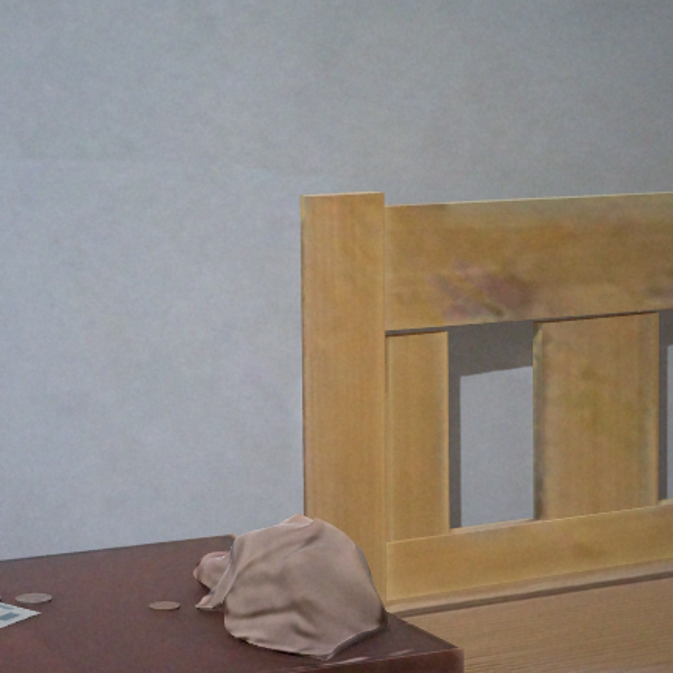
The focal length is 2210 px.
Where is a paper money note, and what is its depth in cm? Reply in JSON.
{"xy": [2, 613], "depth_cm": 137.4}
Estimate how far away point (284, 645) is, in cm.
128.6
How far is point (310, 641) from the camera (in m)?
1.288
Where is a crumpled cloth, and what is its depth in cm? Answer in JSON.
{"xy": [320, 602], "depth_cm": 130.4}
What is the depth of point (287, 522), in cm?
138.0
